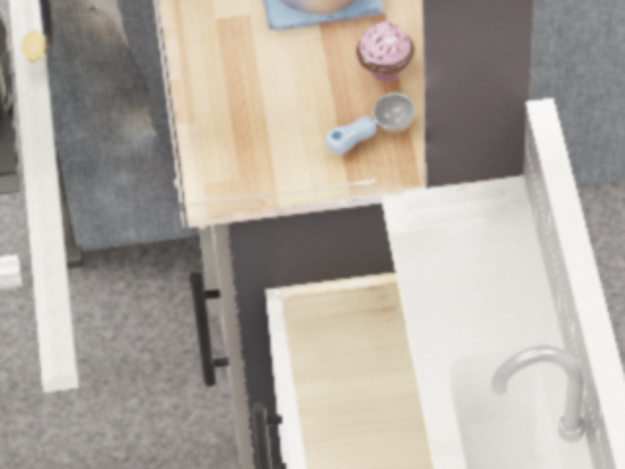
[request] Quick one: how much further out is the point at (34, 458) than the point at (287, 442)? (Unit: m) Digits only.
[reply] 0.54
[request] Quick one: how much further out is the point at (61, 458) than the blue folded cloth at (285, 14)? (Unit: m) Digits only.
[reply] 0.45
[request] Quick one: how much further out is the point at (93, 377) than the point at (416, 106)? (Unit: m) Digits only.
[reply] 0.57
[request] How far does the point at (157, 283) lie from the point of view of this shot? (Unit: m) Digits only.
[reply] 2.81
[request] Is distance camera to the point at (96, 446) smaller than 5.8 m? True or false?
[reply] True.
[request] What's the spatial distance between the point at (157, 283) and the blue folded cloth at (285, 14)? (Unit: m) Digits only.
[reply] 0.65
